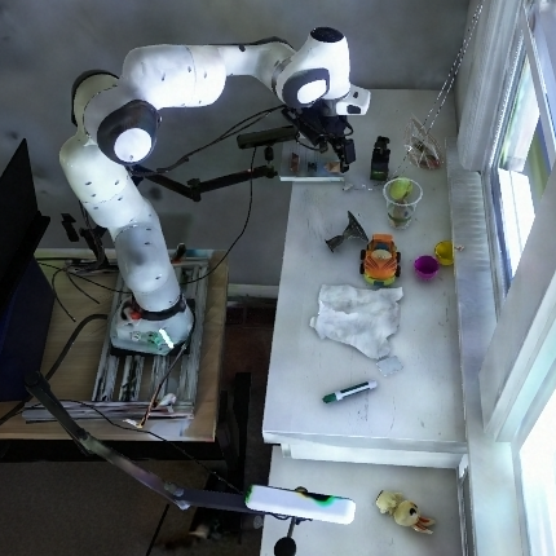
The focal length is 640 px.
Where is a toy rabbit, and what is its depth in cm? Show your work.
Position in the image: (407, 517)
Endpoints: (378, 494), (425, 526)
Span in pixels = sqrt((425 - 378)^2 + (526 - 494)^2) = 57 px
Actual span: about 12.3 cm
Distance from the camera = focal length * actual span / span in pixels = 640 * 12.3 / 57 = 138.1 cm
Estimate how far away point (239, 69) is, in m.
1.341
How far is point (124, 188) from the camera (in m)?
1.255
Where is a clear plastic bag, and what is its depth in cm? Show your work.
Position in the image: (414, 127)
Endpoints: (404, 130), (438, 168)
Span in pixels = sqrt((438 - 404)^2 + (168 - 130)^2) = 51 px
Actual span: about 14.2 cm
Distance from the camera = focal length * actual span / span in pixels = 640 * 14.2 / 51 = 178.2 cm
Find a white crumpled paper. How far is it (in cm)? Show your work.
Position in the image: (343, 309)
Endpoints: (315, 315), (399, 324)
Span in pixels = sqrt((399 - 315)^2 + (324 - 315)^2) = 84 px
Actual span: about 19.5 cm
Distance from the camera = focal length * actual span / span in pixels = 640 * 19.5 / 84 = 148.6 cm
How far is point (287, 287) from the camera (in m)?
1.546
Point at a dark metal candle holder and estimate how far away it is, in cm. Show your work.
Position in the image: (334, 242)
Endpoints: (328, 246), (360, 225)
Span in pixels = sqrt((360 - 328)^2 + (246 - 225)^2) = 38 px
Actual span: about 9.5 cm
Distance from the camera = focal length * actual span / span in pixels = 640 * 9.5 / 38 = 160.0 cm
